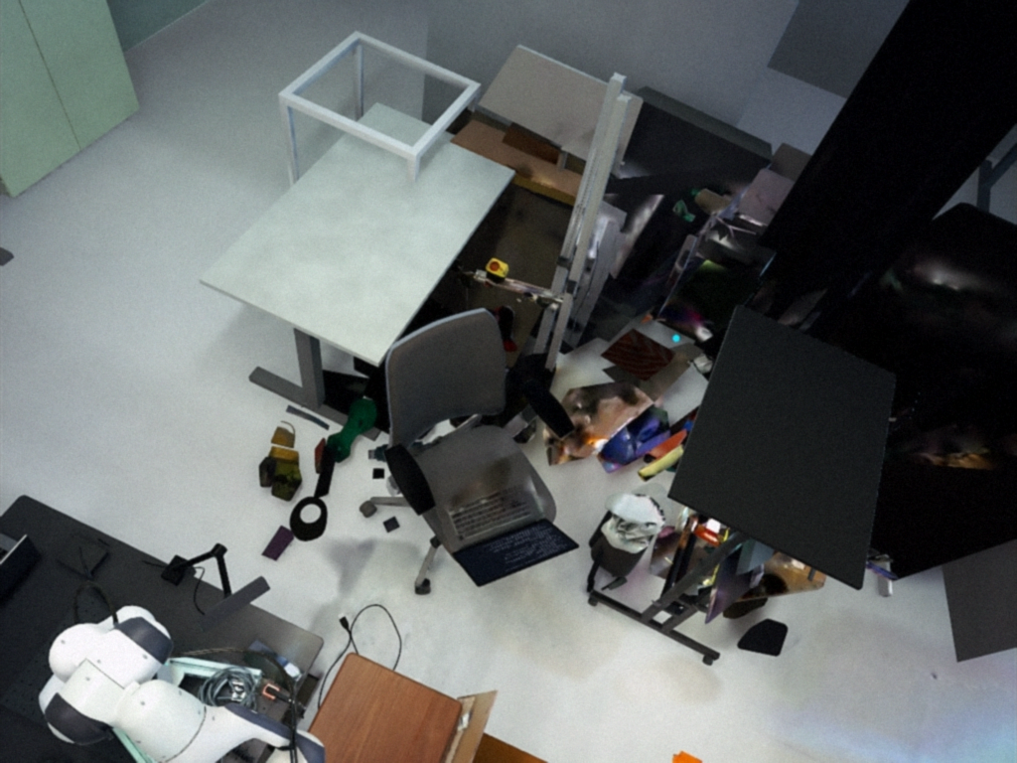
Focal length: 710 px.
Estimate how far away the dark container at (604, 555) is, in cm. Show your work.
Real size ≈ 20.5 cm
Edge pixels: (589, 545), (630, 572)
Size in the image = √((630 - 589)² + (572 - 545)²) = 49 px
Depth = focal length × real size / size in the image = 710 × 20.5 / 49 = 297.0 cm
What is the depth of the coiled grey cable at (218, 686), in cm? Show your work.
Real size ≈ 14.3 cm
Edge pixels: (199, 686), (255, 686)
Size in the image = 255 - 199 = 56 px
Depth = focal length × real size / size in the image = 710 × 14.3 / 56 = 181.3 cm
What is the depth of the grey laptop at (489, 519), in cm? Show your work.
Real size ≈ 34.5 cm
Edge pixels: (445, 537), (539, 500)
Size in the image = √((539 - 445)² + (537 - 500)²) = 101 px
Depth = focal length × real size / size in the image = 710 × 34.5 / 101 = 242.5 cm
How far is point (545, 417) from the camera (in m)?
2.422
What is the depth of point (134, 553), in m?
2.028
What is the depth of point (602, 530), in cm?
277.8
